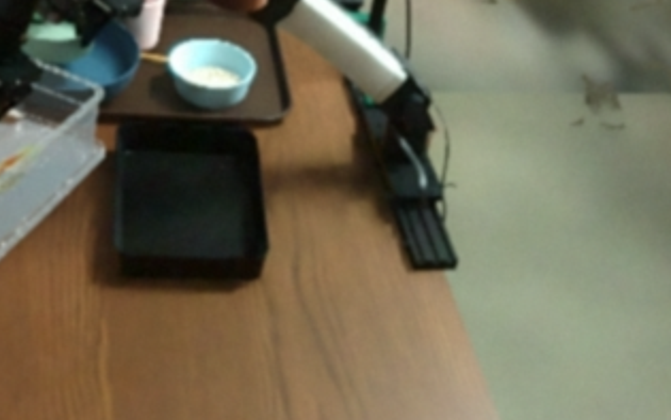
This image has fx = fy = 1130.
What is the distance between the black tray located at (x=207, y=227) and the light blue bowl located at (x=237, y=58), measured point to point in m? 0.35
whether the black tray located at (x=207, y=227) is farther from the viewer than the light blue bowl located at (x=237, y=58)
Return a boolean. false
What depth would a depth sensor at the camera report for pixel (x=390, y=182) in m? 1.56
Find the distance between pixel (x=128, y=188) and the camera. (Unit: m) 1.53
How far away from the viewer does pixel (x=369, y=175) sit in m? 1.63
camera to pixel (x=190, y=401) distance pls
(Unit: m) 1.27
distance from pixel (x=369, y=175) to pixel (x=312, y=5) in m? 0.32
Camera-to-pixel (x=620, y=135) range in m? 3.20
